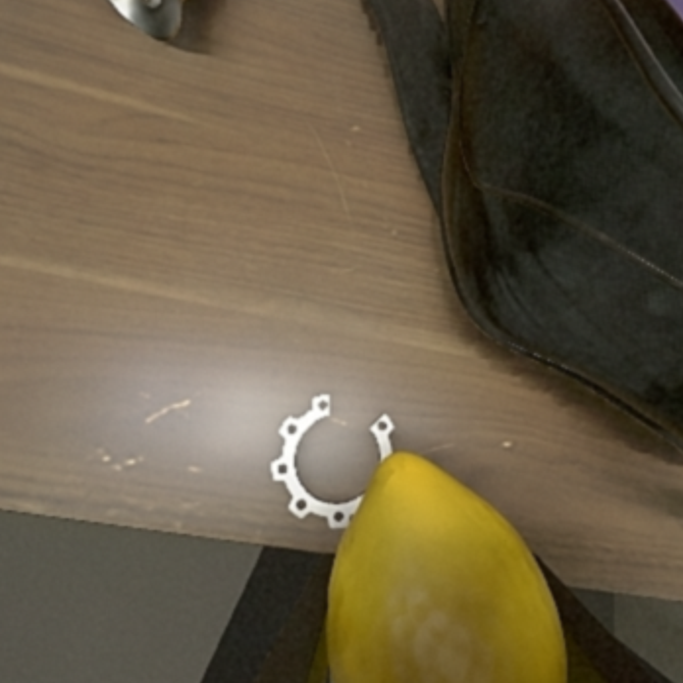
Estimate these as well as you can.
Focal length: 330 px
Input: How much distance separates the camera from point column 678, row 265? (Unit: centimetres)
Output: 8.7 centimeters
Input: Given point column 228, row 120 and the yellow lemon at column 454, row 585, return the one farther from the camera.
Output: Point column 228, row 120
Input: What's the camera's distance to point column 301, row 334? (Unit: centimetres)
Output: 18.0 centimeters
Input: Estimate how far from the lens the notched open ring at column 332, row 509 is. (Unit: centimetres)
Output: 15.9 centimeters
Input: Does the camera see point column 570, row 605 at a greater distance than point column 163, row 275?
Output: No
Input: How far from the camera would you say point column 120, row 99 is? (Unit: centimetres)
Output: 20.6 centimeters
Input: From this vantage point, how far off is point column 126, row 210? (Unit: centimetres)
Output: 19.2 centimeters
Input: Any idea how far the yellow lemon at column 454, row 585 is from the notched open ring at column 332, row 509? (Unit: centimetres)
Output: 9.9 centimeters
